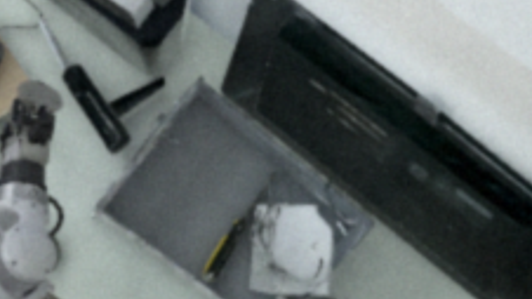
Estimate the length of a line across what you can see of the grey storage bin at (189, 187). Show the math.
Actual size ≈ 23.5 cm
Edges: (179, 277), (286, 150)
Apparent size = √((286 − 179)² + (277 − 150)²) = 166 px
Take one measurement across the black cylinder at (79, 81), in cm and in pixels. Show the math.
Actual size ≈ 23.3 cm
Edges: (40, 21), (124, 150)
Apparent size = √((124 − 40)² + (150 − 21)²) = 154 px
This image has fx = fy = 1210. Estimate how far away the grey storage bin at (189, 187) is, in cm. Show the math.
Distance = focal length × actual size / apparent size = 1210 × 23.5 / 166 = 171.3 cm
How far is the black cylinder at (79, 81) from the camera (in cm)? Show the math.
Distance = focal length × actual size / apparent size = 1210 × 23.3 / 154 = 183.1 cm
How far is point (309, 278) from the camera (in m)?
1.706
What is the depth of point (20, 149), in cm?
155.3
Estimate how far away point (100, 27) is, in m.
1.782
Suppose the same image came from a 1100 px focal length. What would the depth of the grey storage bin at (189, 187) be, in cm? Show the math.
Distance = focal length × actual size / apparent size = 1100 × 23.5 / 166 = 155.7 cm
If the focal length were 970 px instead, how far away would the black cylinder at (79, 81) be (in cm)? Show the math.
Distance = focal length × actual size / apparent size = 970 × 23.3 / 154 = 146.8 cm
